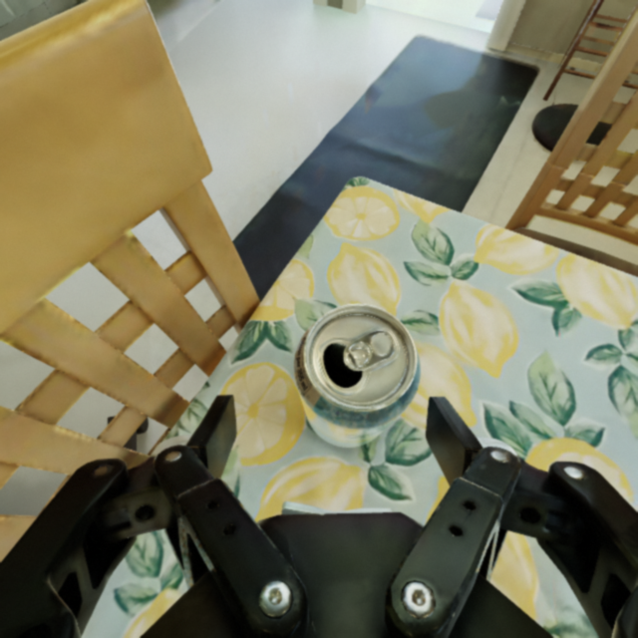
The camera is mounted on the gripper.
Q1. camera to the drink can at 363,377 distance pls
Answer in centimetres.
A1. 16.0

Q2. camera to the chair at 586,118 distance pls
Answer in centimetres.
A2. 53.0

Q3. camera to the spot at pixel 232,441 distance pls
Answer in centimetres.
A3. 14.6

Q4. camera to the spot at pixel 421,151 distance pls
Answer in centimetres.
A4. 146.3

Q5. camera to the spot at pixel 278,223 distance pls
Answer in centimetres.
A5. 130.8

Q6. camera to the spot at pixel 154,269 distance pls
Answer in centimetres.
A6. 23.2

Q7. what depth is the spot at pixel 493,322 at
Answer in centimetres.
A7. 29.8

